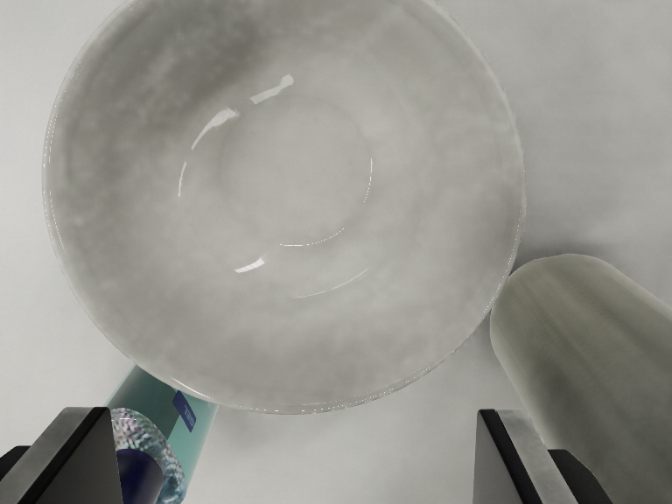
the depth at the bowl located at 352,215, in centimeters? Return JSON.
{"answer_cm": 25.1}
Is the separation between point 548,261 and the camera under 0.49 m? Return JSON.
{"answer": true}
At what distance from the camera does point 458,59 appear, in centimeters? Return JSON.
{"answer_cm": 16.6}
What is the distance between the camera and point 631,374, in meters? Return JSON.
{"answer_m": 0.158}
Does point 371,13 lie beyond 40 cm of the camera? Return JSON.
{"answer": false}
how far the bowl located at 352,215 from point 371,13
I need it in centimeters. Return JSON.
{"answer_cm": 9.3}
